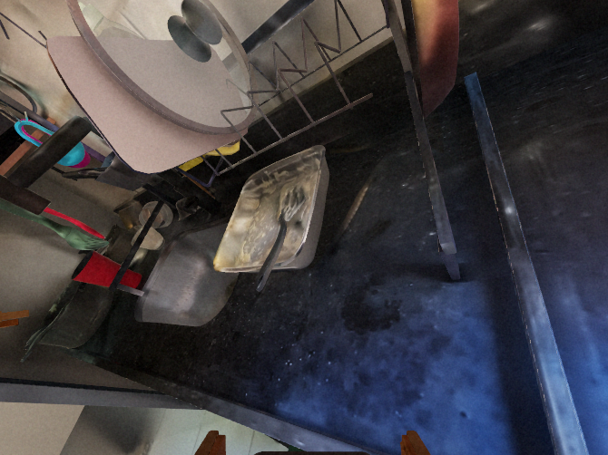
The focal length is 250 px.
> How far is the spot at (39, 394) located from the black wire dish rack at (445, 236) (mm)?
Roughly 1219 millimetres in a straight line.
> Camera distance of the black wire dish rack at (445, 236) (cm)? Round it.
20 centimetres, roughly.
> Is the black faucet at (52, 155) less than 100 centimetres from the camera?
yes
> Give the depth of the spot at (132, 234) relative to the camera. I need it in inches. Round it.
Approximately 35 inches.
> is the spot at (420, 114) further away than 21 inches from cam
no
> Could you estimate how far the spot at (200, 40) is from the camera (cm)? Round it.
The depth is 28 centimetres.
